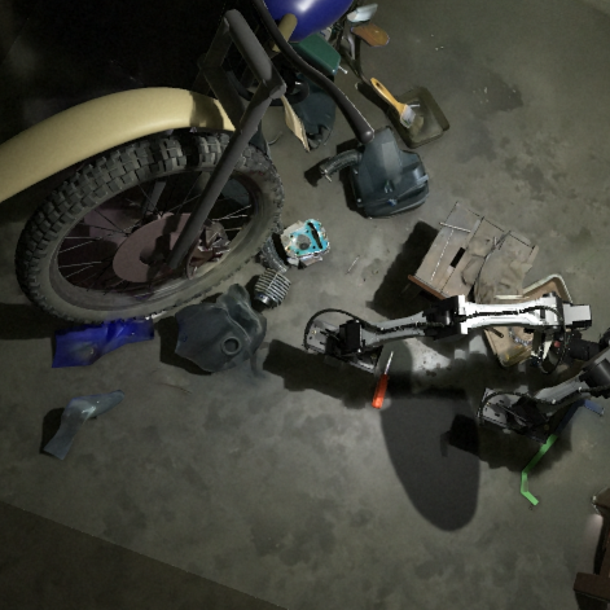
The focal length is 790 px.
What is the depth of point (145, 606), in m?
2.160
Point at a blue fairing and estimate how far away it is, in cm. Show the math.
Position in the image: (88, 350)
Opposite edges: (55, 349), (154, 335)
Size in the image = sqrt((154 - 55)**2 + (349 - 335)**2) = 100 px
Physical size ~ 27.3 cm
Depth = focal length * physical size / size in the image = 790 * 27.3 / 100 = 215.7 cm
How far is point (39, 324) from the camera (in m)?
2.274
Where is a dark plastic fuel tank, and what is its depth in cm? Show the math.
Position in the image: (235, 337)
Opposite edges: (175, 353), (259, 313)
Size in the image = sqrt((259 - 175)**2 + (353 - 313)**2) = 93 px
Physical size ~ 27.3 cm
Depth = focal length * physical size / size in the image = 790 * 27.3 / 93 = 231.9 cm
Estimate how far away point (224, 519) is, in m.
2.243
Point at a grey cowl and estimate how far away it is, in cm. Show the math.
Position in the image: (75, 412)
Opposite edges: (45, 451), (102, 393)
Size in the image = sqrt((102 - 45)**2 + (451 - 393)**2) = 81 px
Physical size ~ 23.4 cm
Depth = focal length * physical size / size in the image = 790 * 23.4 / 81 = 228.2 cm
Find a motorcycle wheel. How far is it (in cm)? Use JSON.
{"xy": [165, 224], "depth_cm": 193.4}
